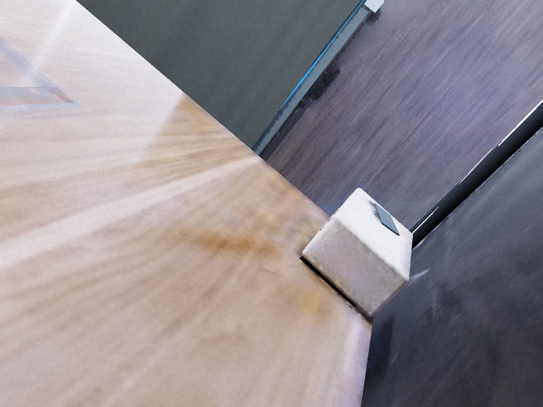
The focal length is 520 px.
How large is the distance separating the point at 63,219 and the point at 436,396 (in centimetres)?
22.4

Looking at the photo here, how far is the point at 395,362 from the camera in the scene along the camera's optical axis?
0.408 meters

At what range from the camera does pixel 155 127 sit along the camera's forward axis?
1.402ft

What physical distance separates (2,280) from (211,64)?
1.615 m

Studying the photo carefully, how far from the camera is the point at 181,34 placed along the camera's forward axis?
5.667 ft

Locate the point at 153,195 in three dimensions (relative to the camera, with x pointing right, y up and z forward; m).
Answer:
(-0.076, 0.006, 0.332)

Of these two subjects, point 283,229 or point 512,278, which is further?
point 283,229

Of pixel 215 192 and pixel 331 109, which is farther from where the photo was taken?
pixel 331 109

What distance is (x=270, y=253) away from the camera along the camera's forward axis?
1.237 ft

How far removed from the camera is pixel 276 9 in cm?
163.9

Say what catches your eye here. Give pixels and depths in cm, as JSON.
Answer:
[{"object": "white box", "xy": [369, 254], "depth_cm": 38.6}]

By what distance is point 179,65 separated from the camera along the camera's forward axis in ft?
5.793

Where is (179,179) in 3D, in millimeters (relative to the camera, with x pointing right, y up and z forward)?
(-67, 18, 376)

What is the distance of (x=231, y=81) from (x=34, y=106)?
1443 millimetres

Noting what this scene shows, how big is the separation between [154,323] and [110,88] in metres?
0.259

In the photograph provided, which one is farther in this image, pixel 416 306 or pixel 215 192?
pixel 416 306

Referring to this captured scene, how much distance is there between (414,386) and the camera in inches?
13.36

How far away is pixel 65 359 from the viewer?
191mm
